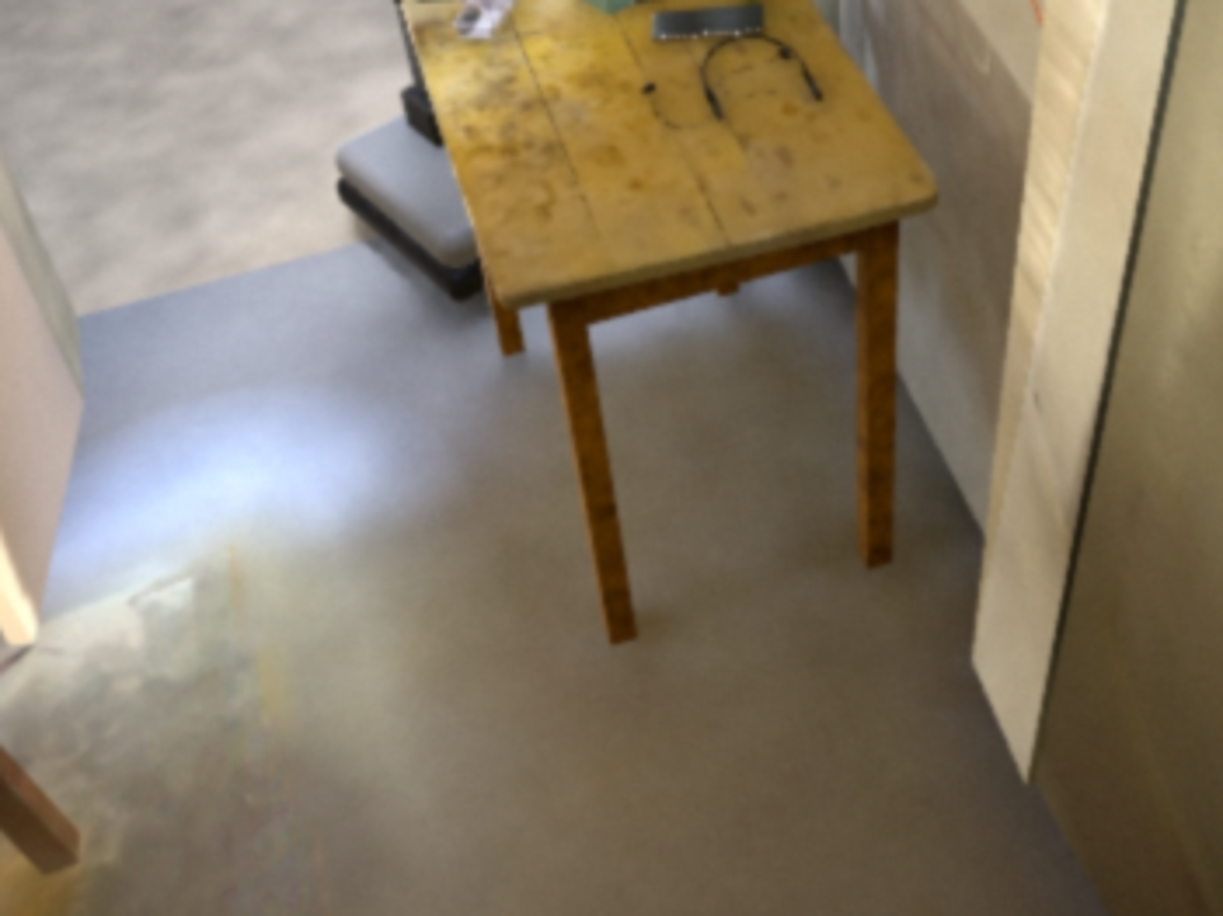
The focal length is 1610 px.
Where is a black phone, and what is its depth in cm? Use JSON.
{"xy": [670, 29], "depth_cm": 238.6}
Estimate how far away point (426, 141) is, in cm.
329.2
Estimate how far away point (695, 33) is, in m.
2.37
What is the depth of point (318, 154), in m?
3.66
